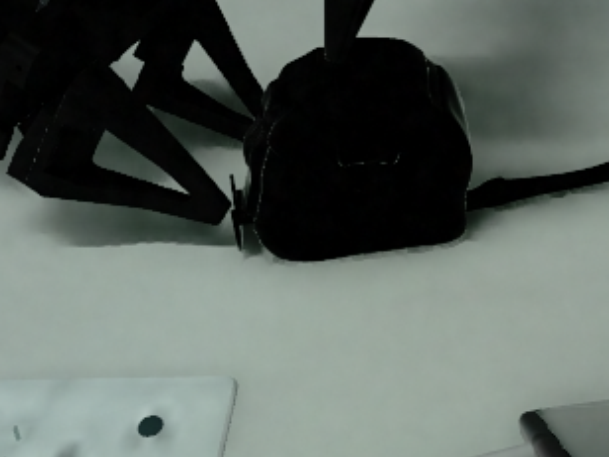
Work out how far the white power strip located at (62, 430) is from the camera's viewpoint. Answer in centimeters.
It's roughly 38 cm from the lens.
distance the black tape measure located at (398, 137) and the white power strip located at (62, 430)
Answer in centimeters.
17 cm
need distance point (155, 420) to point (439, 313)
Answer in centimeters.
~12 cm
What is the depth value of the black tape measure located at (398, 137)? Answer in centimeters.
I'd estimate 37 cm.
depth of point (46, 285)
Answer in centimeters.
45 cm, roughly.
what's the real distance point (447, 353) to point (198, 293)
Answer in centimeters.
I'd say 11 cm.
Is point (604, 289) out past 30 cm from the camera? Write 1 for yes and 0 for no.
1
